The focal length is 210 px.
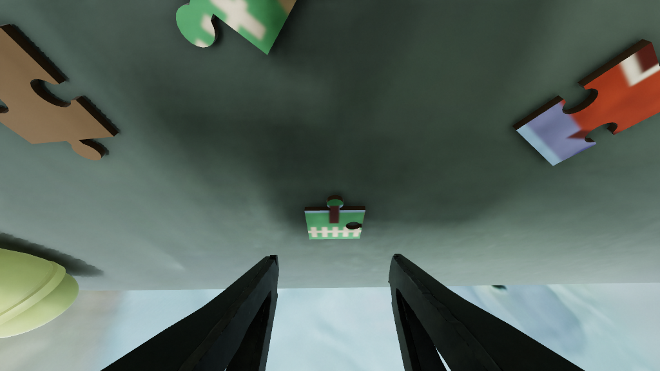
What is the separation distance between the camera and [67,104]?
0.06 m

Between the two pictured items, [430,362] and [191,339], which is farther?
[430,362]

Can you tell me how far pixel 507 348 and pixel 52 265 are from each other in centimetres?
25.3

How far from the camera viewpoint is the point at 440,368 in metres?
0.07

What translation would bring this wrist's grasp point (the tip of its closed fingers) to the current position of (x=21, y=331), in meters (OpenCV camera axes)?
(-0.198, 0.057, 0.042)

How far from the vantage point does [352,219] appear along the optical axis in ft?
0.37

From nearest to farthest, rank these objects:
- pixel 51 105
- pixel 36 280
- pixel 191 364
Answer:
pixel 191 364 < pixel 51 105 < pixel 36 280

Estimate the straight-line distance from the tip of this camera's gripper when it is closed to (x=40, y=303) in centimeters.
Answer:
19.6

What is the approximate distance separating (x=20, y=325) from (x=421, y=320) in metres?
0.23

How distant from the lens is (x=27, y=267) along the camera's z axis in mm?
133

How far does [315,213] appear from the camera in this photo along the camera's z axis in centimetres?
10.7

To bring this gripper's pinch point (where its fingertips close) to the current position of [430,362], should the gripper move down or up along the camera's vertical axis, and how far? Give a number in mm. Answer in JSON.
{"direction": "down", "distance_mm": 21}

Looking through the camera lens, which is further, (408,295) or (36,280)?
(36,280)

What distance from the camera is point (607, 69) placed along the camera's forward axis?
5.7cm

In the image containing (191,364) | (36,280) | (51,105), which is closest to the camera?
(191,364)

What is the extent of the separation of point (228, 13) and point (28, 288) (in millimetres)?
208

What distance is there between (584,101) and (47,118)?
0.16 meters

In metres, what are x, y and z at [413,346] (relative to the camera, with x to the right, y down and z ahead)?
(0.028, 0.055, 0.073)

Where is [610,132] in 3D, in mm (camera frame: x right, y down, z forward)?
(96, -18, 73)

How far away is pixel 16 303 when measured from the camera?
127 mm

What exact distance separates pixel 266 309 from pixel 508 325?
2.90 inches

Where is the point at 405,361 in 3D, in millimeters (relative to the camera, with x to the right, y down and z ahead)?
(26, 61, 75)

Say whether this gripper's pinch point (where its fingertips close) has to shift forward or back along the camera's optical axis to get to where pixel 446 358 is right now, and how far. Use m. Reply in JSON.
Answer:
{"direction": "back", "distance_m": 0.045}

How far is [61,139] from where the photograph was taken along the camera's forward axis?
72 millimetres

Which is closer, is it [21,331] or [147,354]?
[147,354]

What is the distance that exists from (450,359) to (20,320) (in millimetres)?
237

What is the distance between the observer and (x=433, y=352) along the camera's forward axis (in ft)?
0.23
